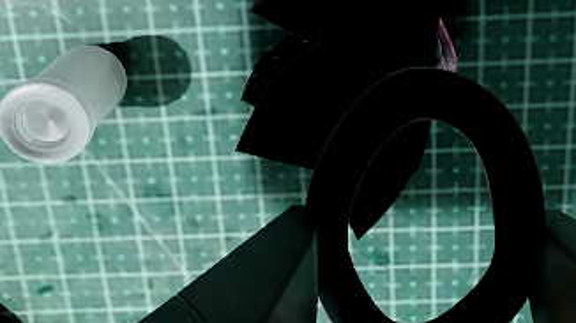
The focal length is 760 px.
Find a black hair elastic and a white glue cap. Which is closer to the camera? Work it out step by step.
Black hair elastic: at (515, 235), depth ≈ 10.2 cm
White glue cap: at (71, 113), depth ≈ 13.8 cm
Comparison: 10.2 < 13.8
Closer to the camera: black hair elastic
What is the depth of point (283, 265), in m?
0.09
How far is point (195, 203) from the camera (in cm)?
17.7
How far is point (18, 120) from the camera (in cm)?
13.9
